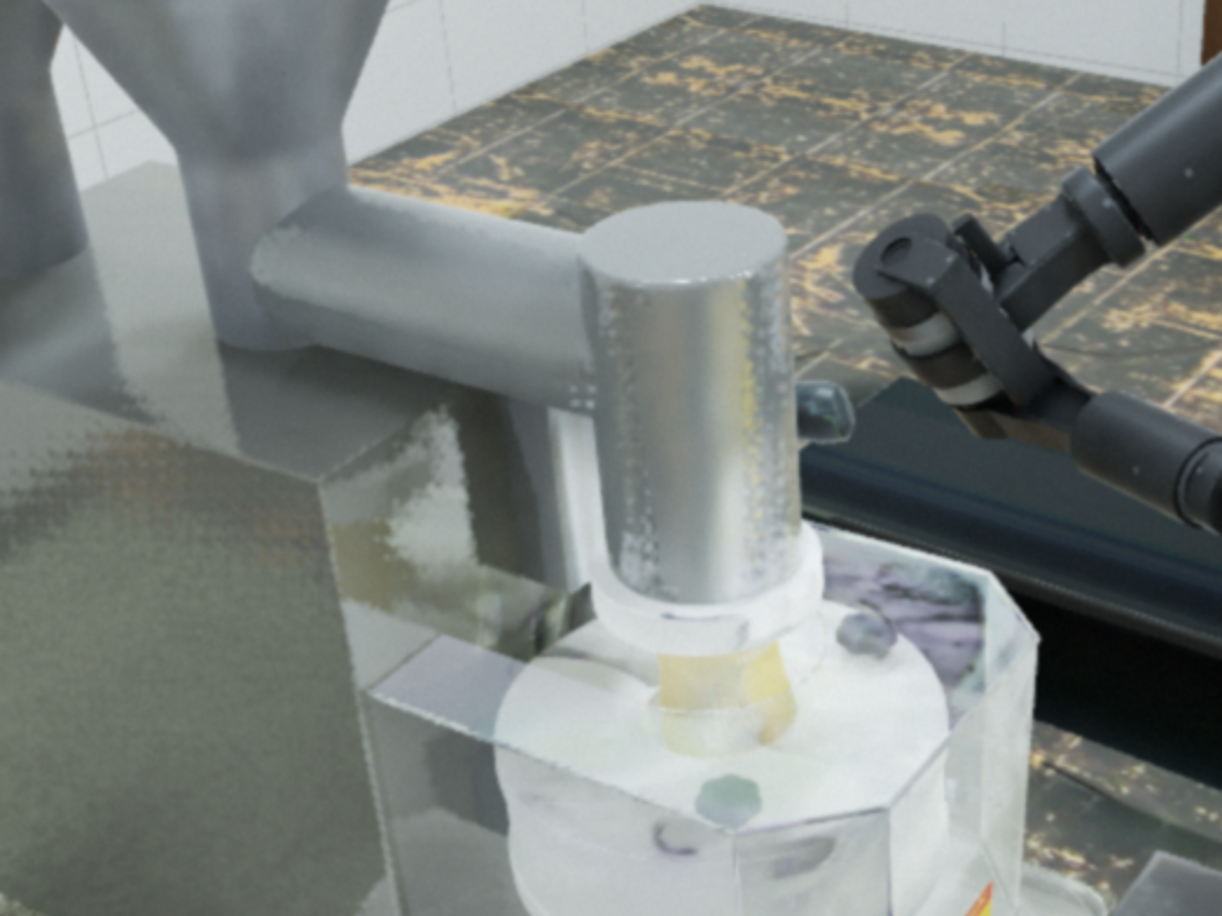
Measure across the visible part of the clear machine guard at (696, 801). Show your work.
True span ≈ 34.6 cm
Opposite edges: (387, 801), (1025, 801)
Apparent span = 1025 - 387 = 638 px
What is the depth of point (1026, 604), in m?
2.66
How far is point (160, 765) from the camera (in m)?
1.20
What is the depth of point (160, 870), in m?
1.26
